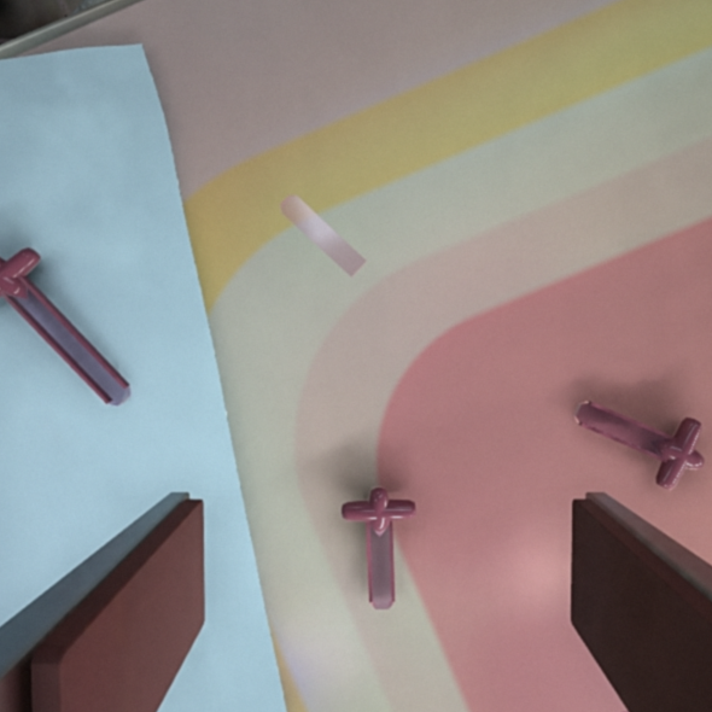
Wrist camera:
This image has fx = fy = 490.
Q: Compute the depth of the surface at column 327, row 51 in camera coordinates. Use cm. Leave out the unit.
A: 11.6
Q: depth from camera for the surface at column 305, row 243
Use cm. Leave out the unit.
A: 12.1
Q: Tell me the distance from the viewpoint to the surface at column 130, row 360. Use cm. Leave out the unit.
A: 12.2
Q: Range to the surface at column 228, row 626? Use cm. Leave out the unit.
A: 12.9
